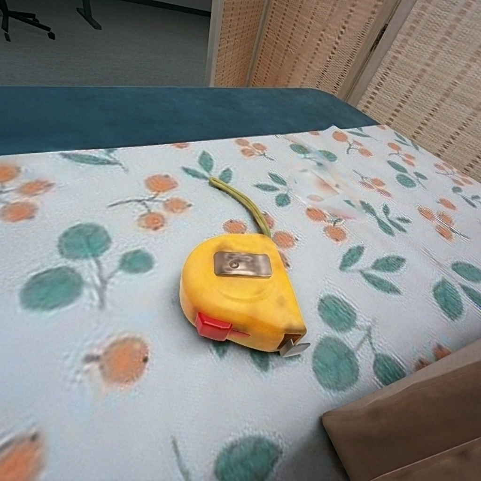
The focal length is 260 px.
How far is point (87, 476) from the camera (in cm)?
10.8
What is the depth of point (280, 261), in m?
0.17
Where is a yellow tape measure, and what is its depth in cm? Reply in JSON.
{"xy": [222, 287], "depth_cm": 14.5}
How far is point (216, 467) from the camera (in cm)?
12.0
